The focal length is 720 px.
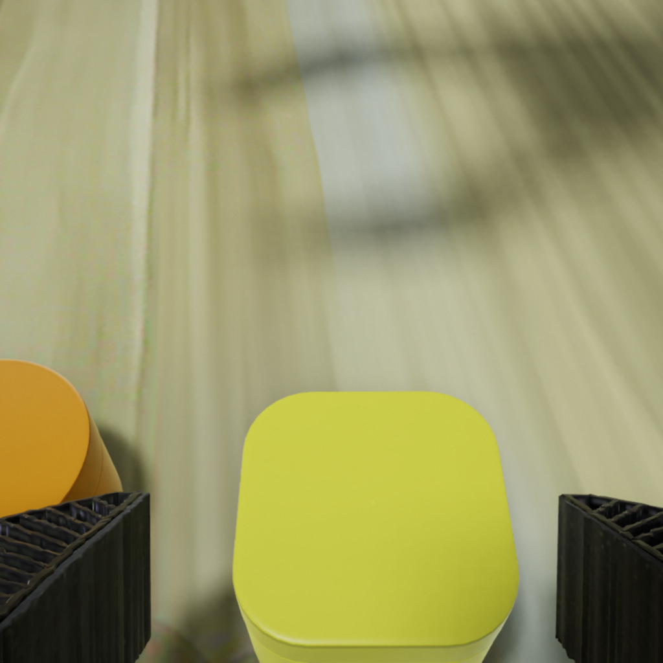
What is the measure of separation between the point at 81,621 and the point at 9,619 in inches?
0.80

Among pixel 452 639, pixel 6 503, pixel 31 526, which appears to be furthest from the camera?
pixel 6 503

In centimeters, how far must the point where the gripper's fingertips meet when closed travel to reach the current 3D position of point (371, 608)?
1.1

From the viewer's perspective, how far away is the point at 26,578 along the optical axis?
0.283 feet

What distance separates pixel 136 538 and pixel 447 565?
58mm

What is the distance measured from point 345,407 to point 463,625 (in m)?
0.052

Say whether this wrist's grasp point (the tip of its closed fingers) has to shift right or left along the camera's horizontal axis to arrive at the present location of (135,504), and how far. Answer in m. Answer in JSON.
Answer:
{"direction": "left", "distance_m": 0.036}

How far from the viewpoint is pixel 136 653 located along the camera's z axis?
0.118 meters

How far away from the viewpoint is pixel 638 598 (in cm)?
9.5

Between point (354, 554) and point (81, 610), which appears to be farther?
point (354, 554)

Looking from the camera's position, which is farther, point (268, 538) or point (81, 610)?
point (268, 538)

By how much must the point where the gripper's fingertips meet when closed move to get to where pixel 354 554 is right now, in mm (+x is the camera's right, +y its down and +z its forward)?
(1, 2, 7)

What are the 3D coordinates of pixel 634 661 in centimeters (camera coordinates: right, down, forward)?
(4.0, 4.4, 9.6)

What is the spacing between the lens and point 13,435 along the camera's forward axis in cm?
16.0

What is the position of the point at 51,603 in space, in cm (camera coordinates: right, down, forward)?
(-3.3, 3.2, 8.5)

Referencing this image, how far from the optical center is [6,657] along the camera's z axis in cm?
7.3

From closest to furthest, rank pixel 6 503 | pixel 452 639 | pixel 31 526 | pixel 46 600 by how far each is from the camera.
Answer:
pixel 46 600 < pixel 31 526 < pixel 452 639 < pixel 6 503

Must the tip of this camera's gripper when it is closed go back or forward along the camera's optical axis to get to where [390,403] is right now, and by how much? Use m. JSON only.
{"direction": "forward", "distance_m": 0.029}

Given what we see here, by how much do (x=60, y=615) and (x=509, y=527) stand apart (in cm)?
8.8

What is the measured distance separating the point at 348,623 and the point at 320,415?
0.147 ft

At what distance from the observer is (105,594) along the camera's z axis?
103 millimetres

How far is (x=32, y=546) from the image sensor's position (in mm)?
96

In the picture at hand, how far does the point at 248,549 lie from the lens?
0.459ft

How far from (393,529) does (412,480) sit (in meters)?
0.012

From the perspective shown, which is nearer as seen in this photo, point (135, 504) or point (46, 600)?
point (46, 600)

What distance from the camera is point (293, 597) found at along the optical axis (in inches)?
5.28

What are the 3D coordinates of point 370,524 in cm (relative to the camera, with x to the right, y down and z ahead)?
(0.8, 3.8, 14.3)
